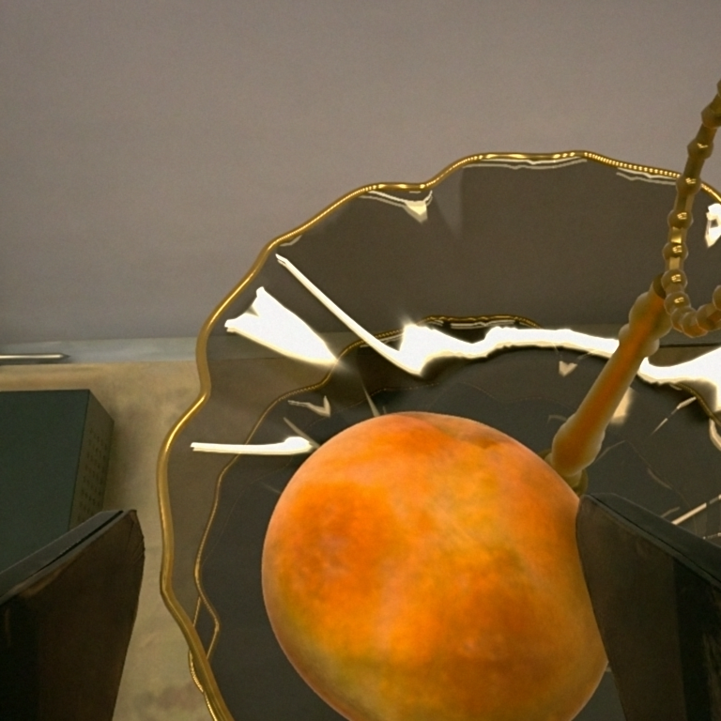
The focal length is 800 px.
Assess if the spot at pixel x=7, y=364 is at a larger distance from the camera than the spot at pixel x=638, y=25. Reply YES or NO.
Answer:
YES
how far away is the spot at pixel x=17, y=612 from the camera in this shot
Answer:
~3.9 inches
The spot at pixel x=92, y=610 is how far from the camera?
Answer:
~4.9 inches
dist the spot at pixel x=470, y=528 to the spot at pixel x=534, y=469?
Answer:
~0.8 inches
distance camera the spot at pixel x=528, y=659
Answer:
~5.2 inches
